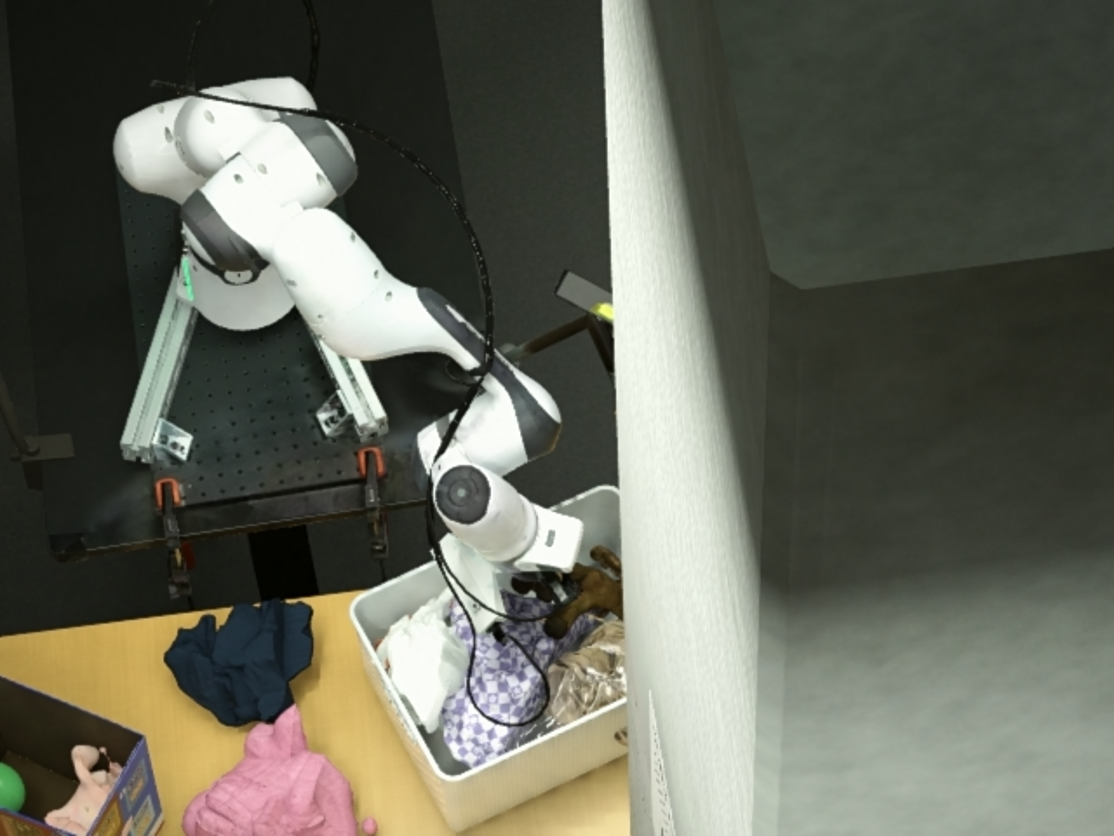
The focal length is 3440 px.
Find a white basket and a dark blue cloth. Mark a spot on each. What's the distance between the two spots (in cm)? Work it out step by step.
White basket: pixel (467, 791), depth: about 420.5 cm
Dark blue cloth: pixel (267, 636), depth: about 434.6 cm
Gap across the image: about 31.4 cm
Depth gap = 434.6 - 420.5 = 14.1 cm
Total distance = sqrt(gap across the image^2 + depth gap^2) = sqrt(31.4^2 + 14.1^2) = 34.4 cm
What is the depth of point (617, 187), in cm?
292.5
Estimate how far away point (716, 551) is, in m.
2.441
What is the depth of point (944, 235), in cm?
318.2
